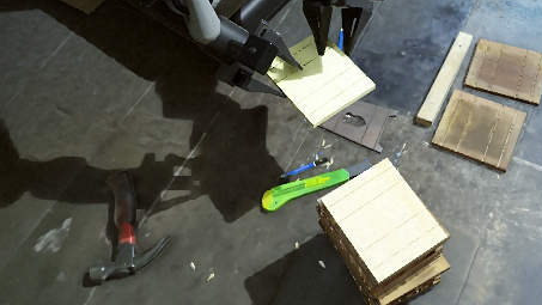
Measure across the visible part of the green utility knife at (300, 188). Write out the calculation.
Physical span ≈ 19.8 cm
Endpoints: (262, 204), (367, 161)
Apparent span = √((367 - 262)² + (204 - 161)²) = 113 px
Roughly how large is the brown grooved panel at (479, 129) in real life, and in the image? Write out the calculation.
Physical span ≈ 13.5 cm
Endpoints: (442, 116), (516, 143)
Apparent span = √((516 - 442)² + (143 - 116)²) = 79 px
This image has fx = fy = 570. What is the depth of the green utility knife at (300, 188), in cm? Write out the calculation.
Distance = focal length × physical span / apparent span = 570 × 19.8 / 113 = 99.9 cm
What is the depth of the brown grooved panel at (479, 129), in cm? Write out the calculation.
Distance = focal length × physical span / apparent span = 570 × 13.5 / 79 = 97.4 cm
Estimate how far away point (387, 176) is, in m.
0.788
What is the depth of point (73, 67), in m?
1.180
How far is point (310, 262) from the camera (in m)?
0.920
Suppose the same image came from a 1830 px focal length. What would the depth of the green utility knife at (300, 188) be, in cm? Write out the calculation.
Distance = focal length × physical span / apparent span = 1830 × 19.8 / 113 = 320.7 cm
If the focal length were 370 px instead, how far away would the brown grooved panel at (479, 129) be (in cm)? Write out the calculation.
Distance = focal length × physical span / apparent span = 370 × 13.5 / 79 = 63.2 cm
